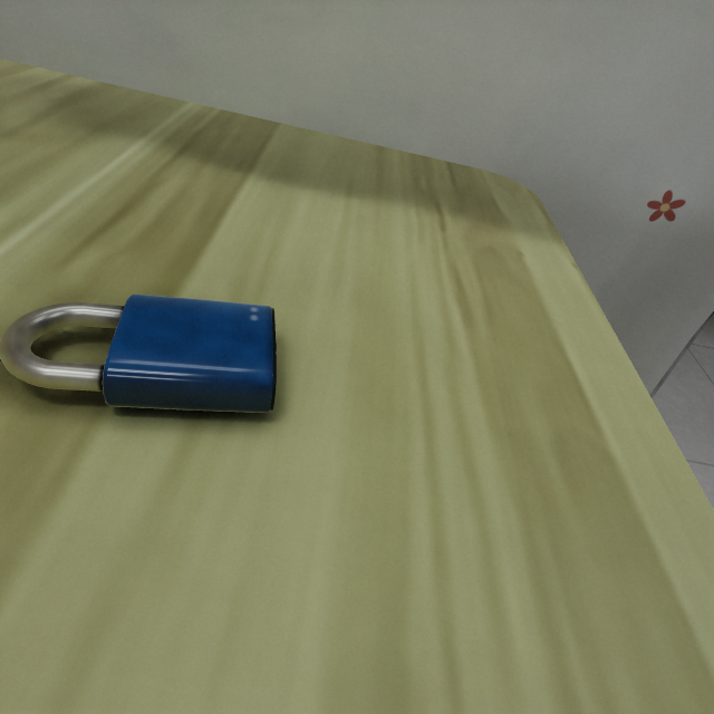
Query: Which is more close to camera, point (489, 20) or the blue padlock at (199, 345)?
Result: blue padlock at (199, 345)
Query: From the camera, how far is point (470, 640)? In centimetres, please.
Result: 9.4
Query: At what distance from the camera does point (662, 79) appear? In centimetres, please.
Result: 32.5
